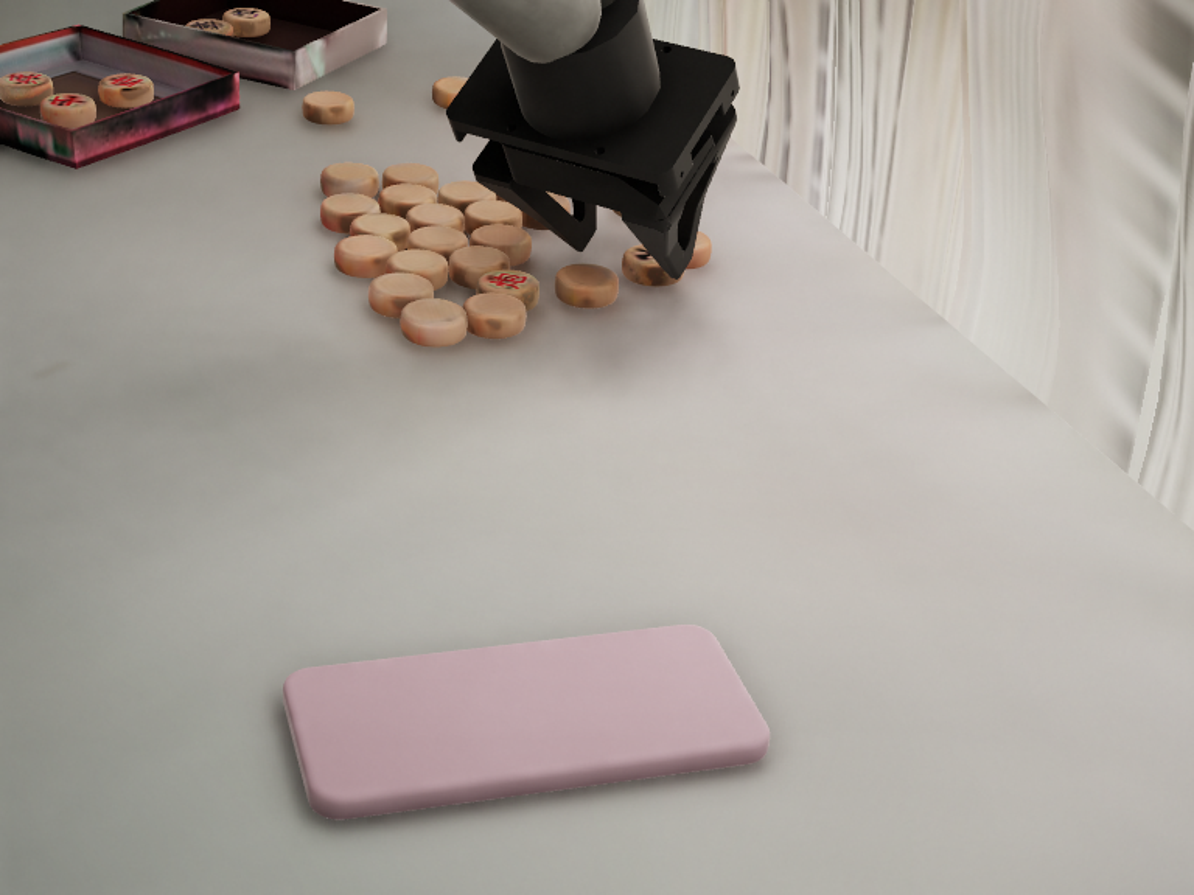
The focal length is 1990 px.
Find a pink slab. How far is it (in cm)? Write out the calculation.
Pixel: (464, 717)
Opposite edges: (295, 747), (744, 687)
Apparent size = sqrt((744 - 295)^2 + (747 - 687)^2) = 453 px
Actual size: about 13.4 cm
Depth = focal length * actual size / apparent size = 1990 * 13.4 / 453 = 58.9 cm
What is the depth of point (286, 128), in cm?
101.1
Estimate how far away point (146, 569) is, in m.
0.648
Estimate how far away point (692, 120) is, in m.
0.766
